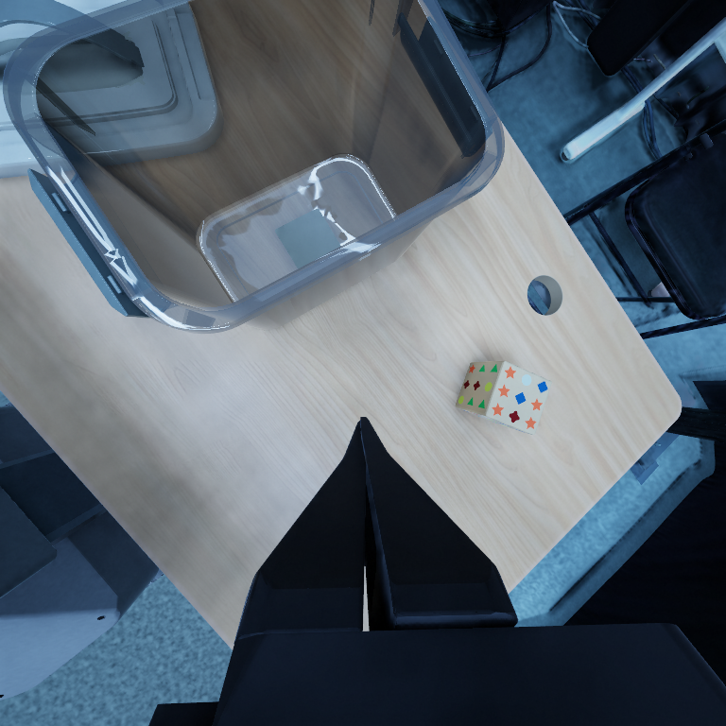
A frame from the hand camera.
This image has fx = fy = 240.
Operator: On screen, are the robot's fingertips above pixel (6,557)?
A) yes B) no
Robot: A
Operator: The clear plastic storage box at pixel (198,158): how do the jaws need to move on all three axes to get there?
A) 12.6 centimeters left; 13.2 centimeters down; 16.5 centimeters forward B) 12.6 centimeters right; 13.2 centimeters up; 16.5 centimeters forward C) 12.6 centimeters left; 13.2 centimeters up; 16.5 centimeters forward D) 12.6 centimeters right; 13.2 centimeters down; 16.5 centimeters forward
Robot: C
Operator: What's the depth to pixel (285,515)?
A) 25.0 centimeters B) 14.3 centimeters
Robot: A
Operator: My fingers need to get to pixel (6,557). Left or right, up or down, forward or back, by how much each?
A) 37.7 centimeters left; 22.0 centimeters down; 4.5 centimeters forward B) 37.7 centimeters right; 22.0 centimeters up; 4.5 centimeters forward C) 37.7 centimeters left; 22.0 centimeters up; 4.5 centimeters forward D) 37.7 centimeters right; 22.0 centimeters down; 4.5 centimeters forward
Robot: A
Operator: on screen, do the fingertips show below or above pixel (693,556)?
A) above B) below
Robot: A
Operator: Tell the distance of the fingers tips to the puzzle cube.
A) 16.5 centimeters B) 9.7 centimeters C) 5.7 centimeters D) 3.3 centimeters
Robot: A
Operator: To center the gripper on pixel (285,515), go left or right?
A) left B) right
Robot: A
